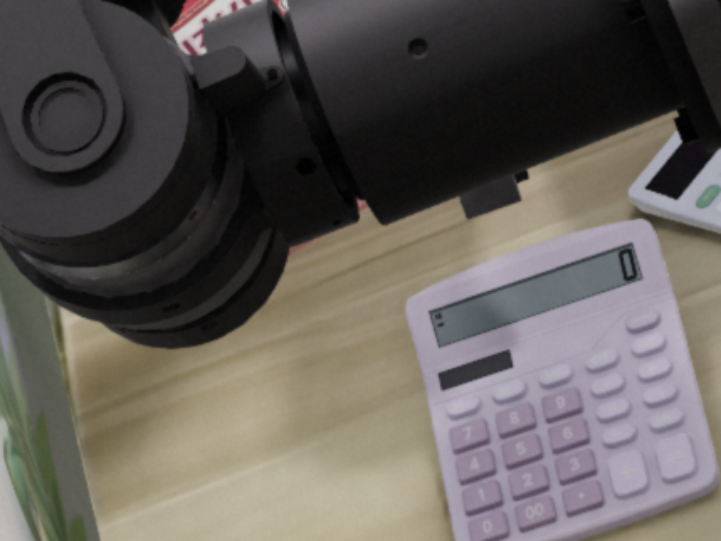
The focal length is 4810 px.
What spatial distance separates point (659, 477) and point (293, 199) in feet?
1.517

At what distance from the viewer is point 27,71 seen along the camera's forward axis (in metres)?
1.607

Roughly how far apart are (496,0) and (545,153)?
6.2cm

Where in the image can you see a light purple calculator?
[573, 326]

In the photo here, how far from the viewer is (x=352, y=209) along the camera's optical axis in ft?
5.473

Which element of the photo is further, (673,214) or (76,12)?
(673,214)

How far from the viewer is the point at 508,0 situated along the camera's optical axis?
63.57 inches

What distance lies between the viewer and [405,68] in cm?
161.8

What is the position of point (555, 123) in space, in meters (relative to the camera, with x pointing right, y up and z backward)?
(0.066, 0.050, -1.631)

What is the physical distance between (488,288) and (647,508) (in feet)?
0.466

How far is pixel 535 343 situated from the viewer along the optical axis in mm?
2125

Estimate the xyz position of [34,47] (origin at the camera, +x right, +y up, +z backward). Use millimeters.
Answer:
(-109, 75, -1609)

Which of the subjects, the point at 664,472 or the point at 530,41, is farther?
the point at 664,472

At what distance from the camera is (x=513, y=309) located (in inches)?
83.96

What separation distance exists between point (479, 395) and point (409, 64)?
1.695 feet

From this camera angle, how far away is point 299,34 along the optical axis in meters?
1.628

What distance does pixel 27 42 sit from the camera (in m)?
1.610
